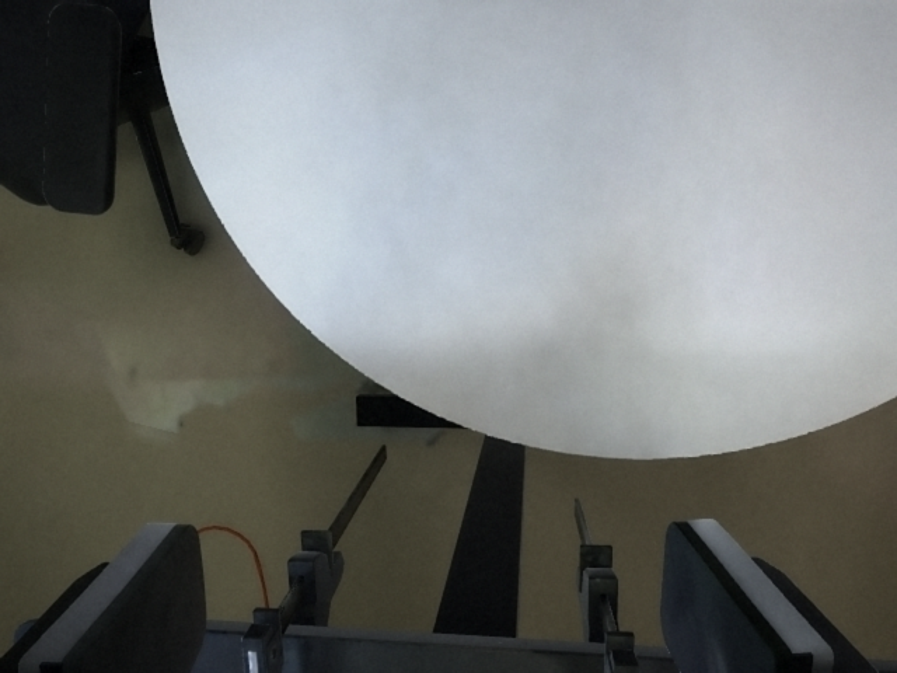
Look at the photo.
(1) How far does the hand have to reach forward to get level with point (x=583, y=663) in centimetres?
Solution: 25.1
(2) From fingertips to point (x=620, y=637), what's the distance in centimetres?
Solution: 30.4
(3) What is the vertical displacement of point (x=603, y=590) from the gripper axis in the gripper's frame in centimetres? Count down as positive.
Solution: 18.8
(4) What distance is point (x=603, y=590) from the camera at in centimetres?
Solution: 44.0
(5) What's the sideways correction so the jaws line up with point (x=603, y=590) in centimetres? Use signs: + is right.
Solution: 10.1
